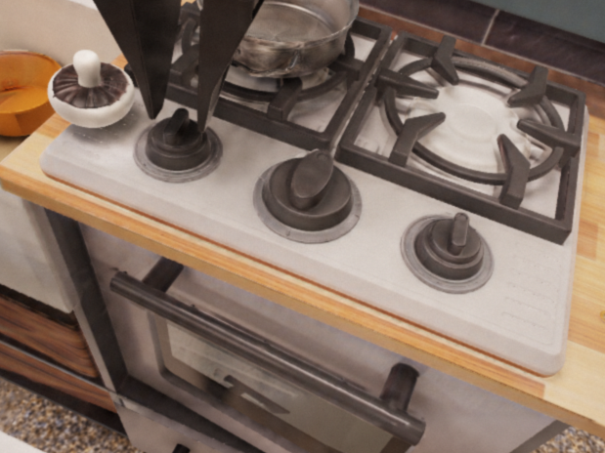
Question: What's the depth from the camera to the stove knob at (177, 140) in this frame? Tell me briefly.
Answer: The depth is 295 mm.

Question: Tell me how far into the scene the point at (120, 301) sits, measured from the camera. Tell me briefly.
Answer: Close to 452 mm.

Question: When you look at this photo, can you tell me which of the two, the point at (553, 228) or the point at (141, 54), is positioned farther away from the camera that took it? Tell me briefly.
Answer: The point at (553, 228) is the more distant one.

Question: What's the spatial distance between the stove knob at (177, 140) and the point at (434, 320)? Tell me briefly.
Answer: I get 161 mm.

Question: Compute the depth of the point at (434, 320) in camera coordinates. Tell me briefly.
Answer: About 270 mm.

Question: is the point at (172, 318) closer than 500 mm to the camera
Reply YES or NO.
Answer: YES

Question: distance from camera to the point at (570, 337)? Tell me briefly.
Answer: Somewhere near 283 mm.

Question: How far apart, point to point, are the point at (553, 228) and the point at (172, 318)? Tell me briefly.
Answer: Roughly 221 mm in a straight line.

